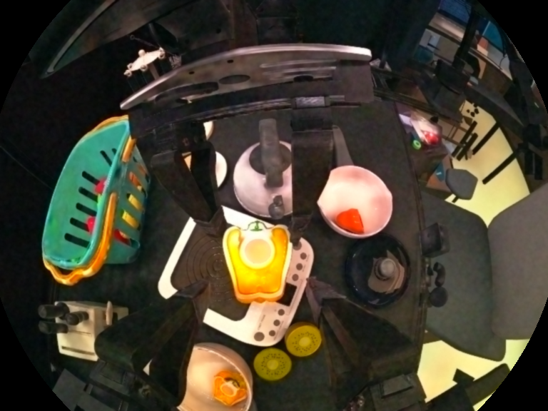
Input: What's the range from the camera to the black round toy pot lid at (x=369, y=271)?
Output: Approximately 9.6 inches.
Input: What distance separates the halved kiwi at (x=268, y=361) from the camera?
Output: Approximately 7.4 inches.
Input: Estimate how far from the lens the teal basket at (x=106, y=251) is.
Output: Approximately 6.6 inches.
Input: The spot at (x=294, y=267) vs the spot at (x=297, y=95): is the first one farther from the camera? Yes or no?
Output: Yes.
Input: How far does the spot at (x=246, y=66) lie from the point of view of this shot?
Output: Approximately 3.1 inches.
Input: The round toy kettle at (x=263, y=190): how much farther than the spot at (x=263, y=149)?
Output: Approximately 1.9 inches.
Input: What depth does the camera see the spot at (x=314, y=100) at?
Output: Approximately 3.3 inches.
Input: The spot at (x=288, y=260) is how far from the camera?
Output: Approximately 5.1 inches.
